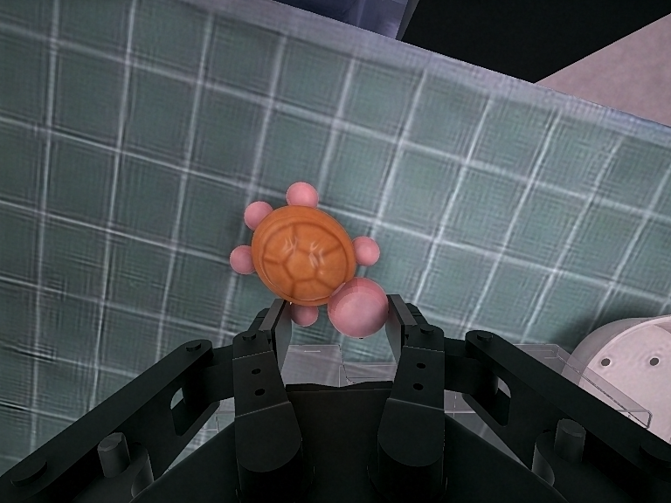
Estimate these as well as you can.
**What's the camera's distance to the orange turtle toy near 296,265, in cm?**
It's roughly 12.7 cm from the lens.

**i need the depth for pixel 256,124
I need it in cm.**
Maybe 16.6 cm.

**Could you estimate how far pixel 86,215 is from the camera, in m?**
Pixel 86,215 sits about 0.177 m away.

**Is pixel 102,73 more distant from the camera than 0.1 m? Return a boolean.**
True

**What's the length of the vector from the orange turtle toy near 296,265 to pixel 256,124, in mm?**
Roughly 90 mm in a straight line.

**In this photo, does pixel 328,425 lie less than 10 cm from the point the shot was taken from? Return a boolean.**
True

